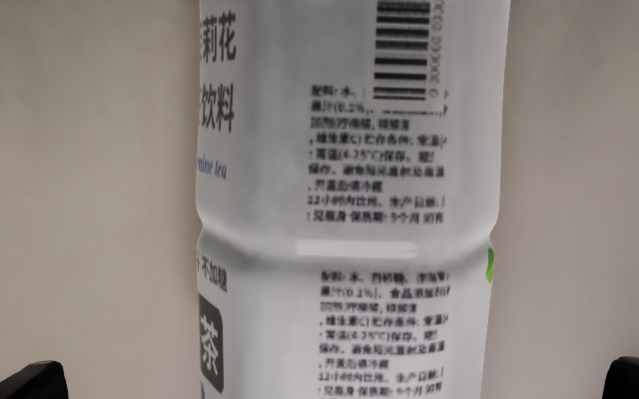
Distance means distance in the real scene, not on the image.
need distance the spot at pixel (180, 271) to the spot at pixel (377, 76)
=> 93 mm
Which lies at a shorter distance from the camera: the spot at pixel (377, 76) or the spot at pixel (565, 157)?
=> the spot at pixel (377, 76)
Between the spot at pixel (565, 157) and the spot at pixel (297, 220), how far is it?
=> 91 mm
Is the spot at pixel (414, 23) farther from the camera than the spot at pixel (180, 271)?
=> no
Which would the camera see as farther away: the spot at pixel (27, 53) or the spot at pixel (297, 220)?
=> the spot at pixel (27, 53)
